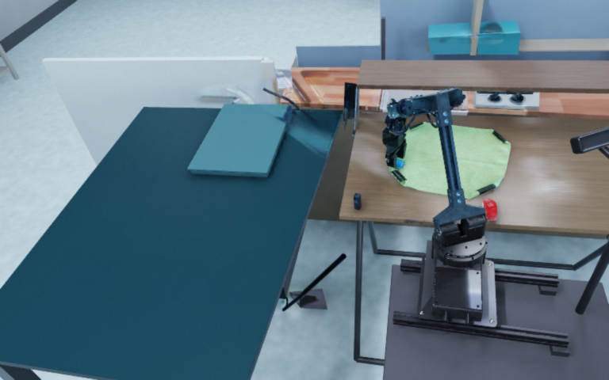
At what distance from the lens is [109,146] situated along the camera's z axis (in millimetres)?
2212

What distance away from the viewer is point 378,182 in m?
1.283

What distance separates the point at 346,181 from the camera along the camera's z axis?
129.9 cm

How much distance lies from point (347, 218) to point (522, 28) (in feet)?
3.928

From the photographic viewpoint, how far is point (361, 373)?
166.2 centimetres

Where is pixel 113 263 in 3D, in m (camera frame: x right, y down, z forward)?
(-0.464, 0.178, 1.156)

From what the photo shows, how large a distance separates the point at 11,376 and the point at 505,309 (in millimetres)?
1122

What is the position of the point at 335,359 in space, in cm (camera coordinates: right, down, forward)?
(11.0, 61.0, 171.2)

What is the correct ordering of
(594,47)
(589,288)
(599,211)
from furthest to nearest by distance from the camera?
(594,47) > (599,211) > (589,288)

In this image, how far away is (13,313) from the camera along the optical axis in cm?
107.5

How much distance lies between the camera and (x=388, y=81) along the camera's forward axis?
4.653 ft

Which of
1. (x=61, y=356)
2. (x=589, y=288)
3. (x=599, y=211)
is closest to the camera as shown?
(x=589, y=288)

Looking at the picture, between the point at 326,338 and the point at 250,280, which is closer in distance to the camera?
the point at 250,280

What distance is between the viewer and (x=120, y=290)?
1.092m

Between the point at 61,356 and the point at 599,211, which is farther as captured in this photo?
the point at 599,211

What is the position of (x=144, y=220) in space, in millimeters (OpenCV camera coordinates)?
(-422, 81, 1256)

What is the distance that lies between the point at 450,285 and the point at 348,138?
1.026 meters

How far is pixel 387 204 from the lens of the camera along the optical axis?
3.995 ft

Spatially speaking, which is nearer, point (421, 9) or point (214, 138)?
point (214, 138)

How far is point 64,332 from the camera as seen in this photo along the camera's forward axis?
3.360 ft

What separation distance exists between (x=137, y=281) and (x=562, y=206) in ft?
3.372

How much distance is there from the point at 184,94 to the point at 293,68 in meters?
0.466

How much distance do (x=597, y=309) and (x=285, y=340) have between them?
1.108m
